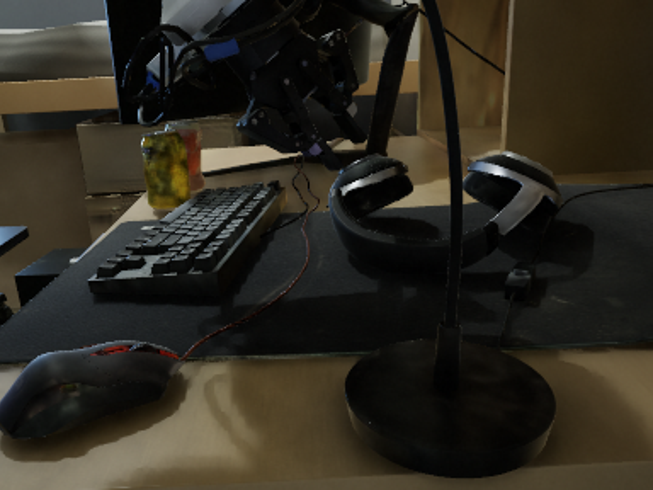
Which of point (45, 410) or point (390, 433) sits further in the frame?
point (45, 410)

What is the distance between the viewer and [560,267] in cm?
56.4

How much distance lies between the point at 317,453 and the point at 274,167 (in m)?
0.885

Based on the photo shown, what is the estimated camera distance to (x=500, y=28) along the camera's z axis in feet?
4.604

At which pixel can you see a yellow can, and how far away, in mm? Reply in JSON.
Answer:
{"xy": [172, 186], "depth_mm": 848}

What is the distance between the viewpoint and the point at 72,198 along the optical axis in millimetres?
2228

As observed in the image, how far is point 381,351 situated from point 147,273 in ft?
0.848

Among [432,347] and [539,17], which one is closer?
[432,347]

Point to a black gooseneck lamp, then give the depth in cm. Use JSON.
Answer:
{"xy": [487, 421], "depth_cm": 32.0}

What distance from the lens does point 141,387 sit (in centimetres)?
36.7

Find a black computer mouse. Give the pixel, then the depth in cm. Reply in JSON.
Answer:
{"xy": [135, 383], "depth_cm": 36.4}

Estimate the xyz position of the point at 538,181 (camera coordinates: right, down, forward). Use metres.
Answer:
(0.212, -0.064, 0.597)

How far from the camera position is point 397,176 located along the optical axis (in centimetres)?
71.2

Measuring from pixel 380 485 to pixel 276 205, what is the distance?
51.7 cm

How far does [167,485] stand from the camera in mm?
305

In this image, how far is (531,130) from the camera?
878mm

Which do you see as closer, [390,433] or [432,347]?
[390,433]

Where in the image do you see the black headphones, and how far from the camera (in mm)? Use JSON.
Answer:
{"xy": [364, 191], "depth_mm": 676}

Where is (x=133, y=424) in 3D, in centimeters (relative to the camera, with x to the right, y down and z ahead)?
(-12.2, 11.4, 35.8)

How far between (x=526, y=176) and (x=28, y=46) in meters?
1.930

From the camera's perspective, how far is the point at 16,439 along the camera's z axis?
345 millimetres
